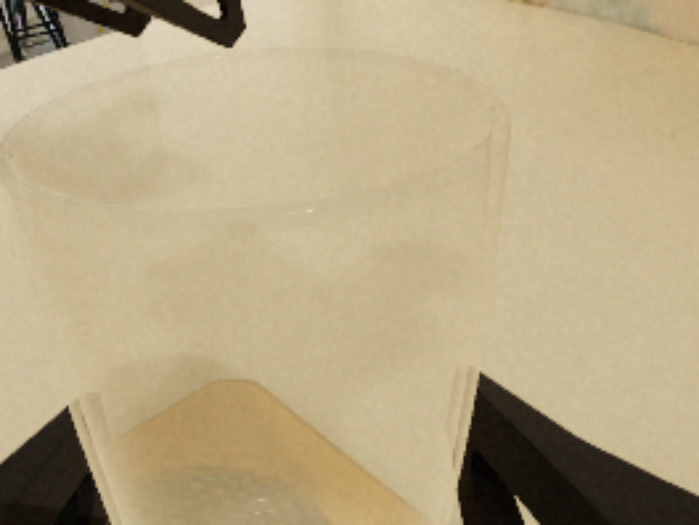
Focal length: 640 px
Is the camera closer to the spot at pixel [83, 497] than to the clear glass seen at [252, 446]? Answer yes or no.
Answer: no
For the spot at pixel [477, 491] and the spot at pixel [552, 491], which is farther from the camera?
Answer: spot at pixel [477, 491]
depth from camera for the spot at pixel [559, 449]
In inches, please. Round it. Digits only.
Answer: 3
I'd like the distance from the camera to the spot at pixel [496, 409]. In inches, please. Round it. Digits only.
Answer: 4
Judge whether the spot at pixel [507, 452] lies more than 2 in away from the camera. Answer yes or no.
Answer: yes
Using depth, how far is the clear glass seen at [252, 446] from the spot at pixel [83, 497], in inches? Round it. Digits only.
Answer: 2
